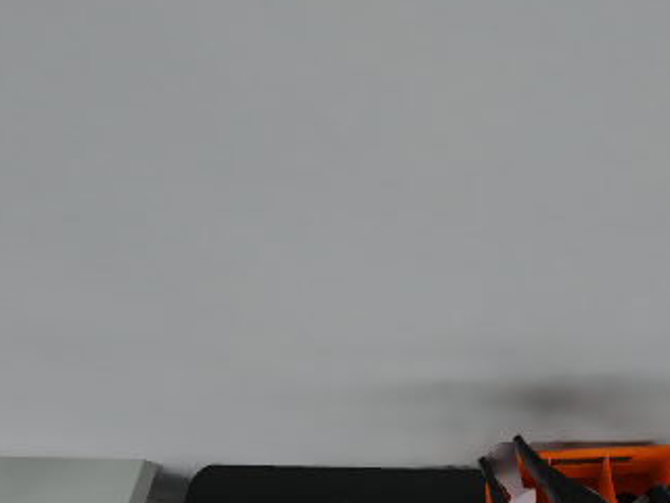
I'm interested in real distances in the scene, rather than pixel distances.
Please determine how far apart the spot at (407,411) and the spot at (122,466) are. Use a full sentence. Answer: The spot at (122,466) lies at a distance from the spot at (407,411) of about 506 millimeters.
Report the depth value at the spot at (631,110). Use a full sentence. Answer: The camera is separated from the spot at (631,110) by 144 millimeters.
what is distance of the spot at (65,455) to the camera
Use a full sentence. Answer: Along the camera's viewing axis, the spot at (65,455) is 793 millimeters out.
How much distance separates the camera from the spot at (622,149)? Use a full sentence. Answer: The spot at (622,149) appears at a camera distance of 157 millimeters.
Which is the far one, the spot at (122,466) or the spot at (547,323)? Use a full sentence. Answer: Comparing the spot at (122,466) with the spot at (547,323), the object at greater depth is the spot at (122,466).
distance the spot at (65,455) and the spot at (95,476)
Use a full sentence. Answer: The Euclidean distance from the spot at (65,455) to the spot at (95,476) measures 55 millimeters.
